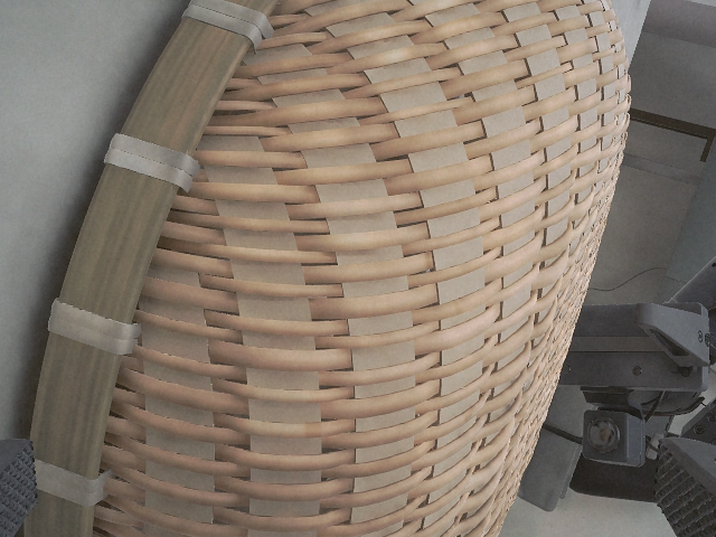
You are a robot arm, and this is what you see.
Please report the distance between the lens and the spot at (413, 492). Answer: 0.165 m
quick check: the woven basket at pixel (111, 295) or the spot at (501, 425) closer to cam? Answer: the woven basket at pixel (111, 295)
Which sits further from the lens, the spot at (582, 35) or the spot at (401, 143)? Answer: the spot at (582, 35)
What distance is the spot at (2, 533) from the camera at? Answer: 0.102 m
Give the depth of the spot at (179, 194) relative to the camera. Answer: 0.147 m
